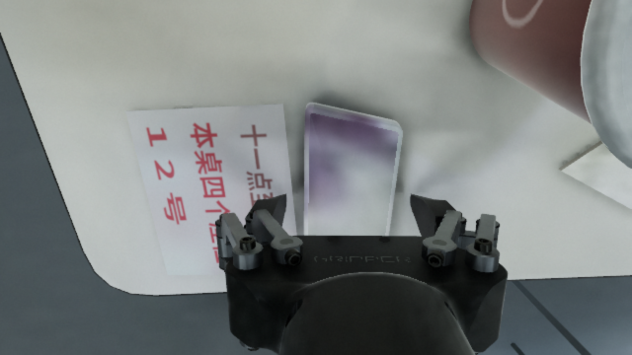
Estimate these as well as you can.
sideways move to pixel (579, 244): right: 162 mm
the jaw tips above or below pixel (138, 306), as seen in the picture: above
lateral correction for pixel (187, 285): left
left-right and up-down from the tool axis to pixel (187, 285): left: 121 mm; down: 81 mm
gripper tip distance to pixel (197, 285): 140 mm
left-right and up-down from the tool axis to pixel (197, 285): left: 113 mm; down: 81 mm
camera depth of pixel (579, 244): 244 mm
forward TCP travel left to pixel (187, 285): 17 mm
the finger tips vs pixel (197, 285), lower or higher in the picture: higher
